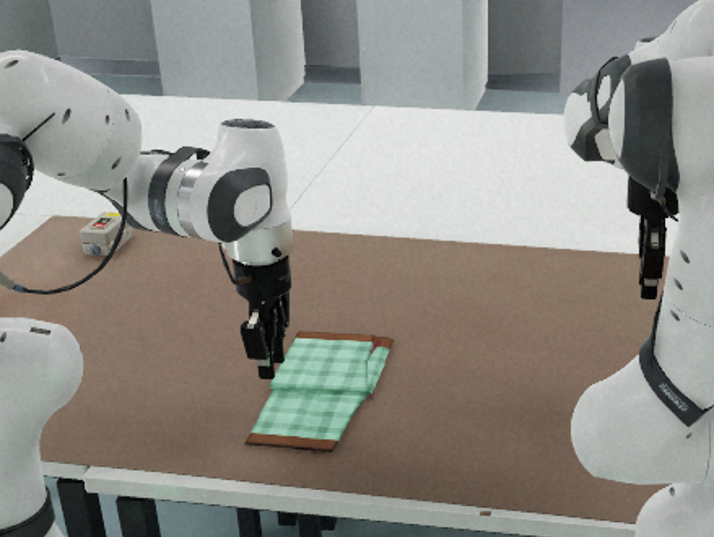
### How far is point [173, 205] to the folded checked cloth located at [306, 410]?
about 1.3 feet

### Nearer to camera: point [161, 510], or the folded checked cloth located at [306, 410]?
the folded checked cloth located at [306, 410]

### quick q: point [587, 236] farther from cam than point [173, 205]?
yes

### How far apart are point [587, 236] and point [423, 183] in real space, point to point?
about 1.4 feet

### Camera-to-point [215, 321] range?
about 6.2 feet

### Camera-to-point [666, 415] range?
about 3.4 feet

